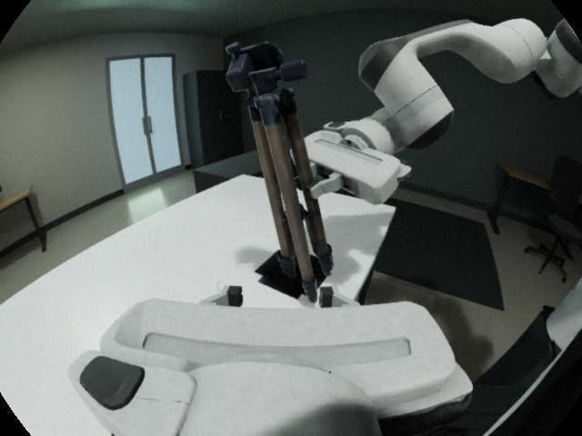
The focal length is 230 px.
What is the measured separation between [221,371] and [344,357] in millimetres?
64

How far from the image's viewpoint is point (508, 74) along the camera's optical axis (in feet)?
0.709

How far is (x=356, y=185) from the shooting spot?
31.3cm

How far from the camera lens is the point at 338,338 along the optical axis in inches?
4.34

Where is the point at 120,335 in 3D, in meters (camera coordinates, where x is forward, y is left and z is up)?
(0.089, 0.090, -0.062)

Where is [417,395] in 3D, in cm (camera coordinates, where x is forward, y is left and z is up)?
(7.4, -5.8, -8.1)

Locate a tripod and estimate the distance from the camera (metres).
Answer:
(265,108), 0.226 metres

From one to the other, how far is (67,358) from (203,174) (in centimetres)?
138.8

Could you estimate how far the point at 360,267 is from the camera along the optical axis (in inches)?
21.31

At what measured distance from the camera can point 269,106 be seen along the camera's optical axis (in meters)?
0.225

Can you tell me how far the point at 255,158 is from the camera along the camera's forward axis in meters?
1.775

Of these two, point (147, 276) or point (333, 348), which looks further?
point (147, 276)

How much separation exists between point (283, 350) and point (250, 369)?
49mm

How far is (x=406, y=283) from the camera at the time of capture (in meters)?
1.462

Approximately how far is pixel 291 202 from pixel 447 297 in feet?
5.184

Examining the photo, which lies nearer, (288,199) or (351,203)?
(288,199)

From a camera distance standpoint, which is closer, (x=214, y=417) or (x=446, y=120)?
(x=214, y=417)

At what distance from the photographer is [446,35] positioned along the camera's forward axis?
0.762 ft
